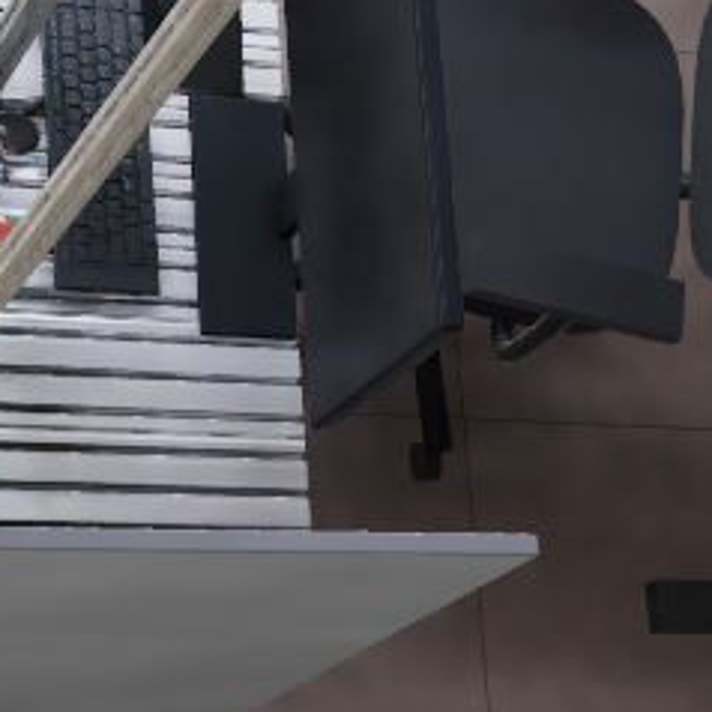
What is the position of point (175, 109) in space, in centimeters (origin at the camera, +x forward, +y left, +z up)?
(273.8, 19.3, 26.3)

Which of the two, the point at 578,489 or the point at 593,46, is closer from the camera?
the point at 593,46

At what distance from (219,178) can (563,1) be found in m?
0.757

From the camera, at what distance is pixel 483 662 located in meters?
3.510

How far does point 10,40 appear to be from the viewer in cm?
245.3

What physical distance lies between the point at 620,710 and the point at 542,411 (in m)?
0.428

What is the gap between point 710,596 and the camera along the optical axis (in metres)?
3.631

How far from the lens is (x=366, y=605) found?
2.519 metres

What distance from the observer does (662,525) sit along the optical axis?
367.8cm

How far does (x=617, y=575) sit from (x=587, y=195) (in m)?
0.652

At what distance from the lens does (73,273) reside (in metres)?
2.610

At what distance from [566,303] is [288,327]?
1.225 ft

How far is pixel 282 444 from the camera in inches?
104.97

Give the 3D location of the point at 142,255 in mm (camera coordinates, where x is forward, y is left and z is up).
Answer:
(2650, 220, 103)

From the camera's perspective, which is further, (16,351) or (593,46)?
(593,46)

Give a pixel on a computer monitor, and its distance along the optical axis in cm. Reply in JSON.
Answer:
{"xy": [345, 106], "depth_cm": 250.9}

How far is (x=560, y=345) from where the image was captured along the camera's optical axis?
3.705 m

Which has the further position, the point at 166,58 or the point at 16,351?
the point at 16,351
